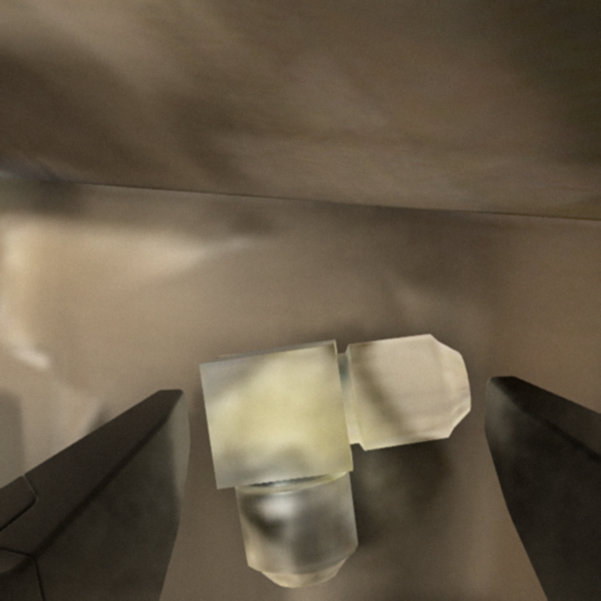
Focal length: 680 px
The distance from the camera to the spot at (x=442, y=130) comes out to 0.070 metres.
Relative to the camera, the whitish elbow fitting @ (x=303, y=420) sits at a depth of 0.101 metres.
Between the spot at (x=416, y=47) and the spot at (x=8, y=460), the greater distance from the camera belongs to the spot at (x=8, y=460).
